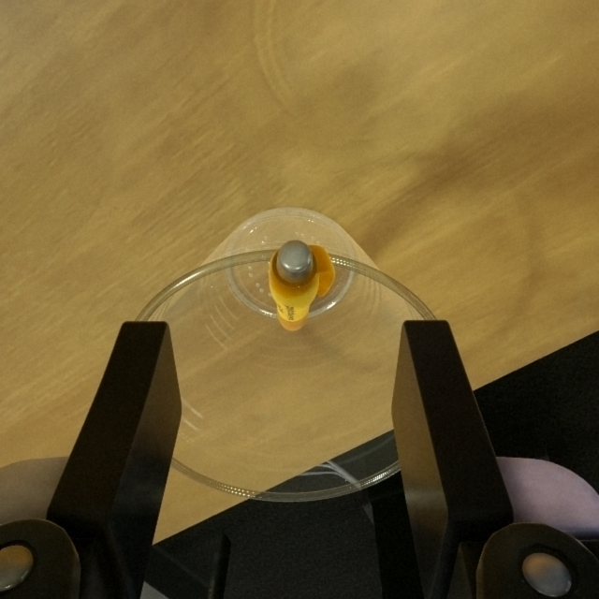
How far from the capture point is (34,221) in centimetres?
21.9

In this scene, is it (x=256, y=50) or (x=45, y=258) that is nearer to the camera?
(x=256, y=50)

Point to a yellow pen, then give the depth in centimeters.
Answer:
(294, 296), 12.0 centimeters

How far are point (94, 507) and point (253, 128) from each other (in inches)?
6.23

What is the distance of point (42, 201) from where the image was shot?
215 millimetres

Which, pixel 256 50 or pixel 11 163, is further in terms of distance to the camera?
pixel 11 163

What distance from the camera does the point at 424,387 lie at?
7.9 centimetres

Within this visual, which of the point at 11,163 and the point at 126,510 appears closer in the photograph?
the point at 126,510

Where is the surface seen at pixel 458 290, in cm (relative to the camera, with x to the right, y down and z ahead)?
(6.5, -0.4, 23.7)

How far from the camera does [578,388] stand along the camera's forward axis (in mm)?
1218

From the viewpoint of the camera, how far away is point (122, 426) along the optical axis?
0.074 m

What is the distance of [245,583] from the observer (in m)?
1.618

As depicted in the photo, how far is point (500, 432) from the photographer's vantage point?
1.141 metres

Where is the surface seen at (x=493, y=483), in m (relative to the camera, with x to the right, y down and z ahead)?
(0.022, 0.021, 0.067)

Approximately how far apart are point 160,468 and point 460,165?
0.525ft

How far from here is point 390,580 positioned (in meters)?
0.526

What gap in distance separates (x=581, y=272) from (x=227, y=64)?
6.18 inches

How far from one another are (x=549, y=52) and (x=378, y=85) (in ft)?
0.180
